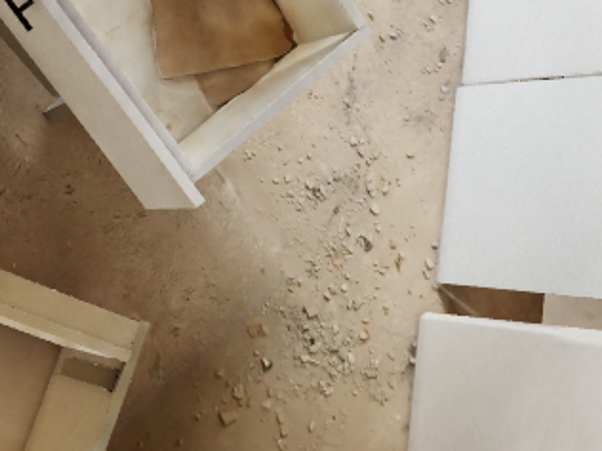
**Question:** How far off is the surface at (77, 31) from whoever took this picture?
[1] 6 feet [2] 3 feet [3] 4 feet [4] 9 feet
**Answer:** 1

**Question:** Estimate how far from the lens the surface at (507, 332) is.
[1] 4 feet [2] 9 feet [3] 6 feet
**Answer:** 2

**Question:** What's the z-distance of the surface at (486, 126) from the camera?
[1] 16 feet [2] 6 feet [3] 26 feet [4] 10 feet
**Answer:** 4

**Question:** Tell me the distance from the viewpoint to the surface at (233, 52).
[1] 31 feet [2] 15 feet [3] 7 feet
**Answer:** 3

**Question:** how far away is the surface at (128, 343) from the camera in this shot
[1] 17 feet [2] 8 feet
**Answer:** 2

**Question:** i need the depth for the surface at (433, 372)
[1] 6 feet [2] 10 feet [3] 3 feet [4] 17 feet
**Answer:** 2

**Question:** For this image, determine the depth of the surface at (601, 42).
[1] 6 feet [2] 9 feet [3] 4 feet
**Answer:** 2

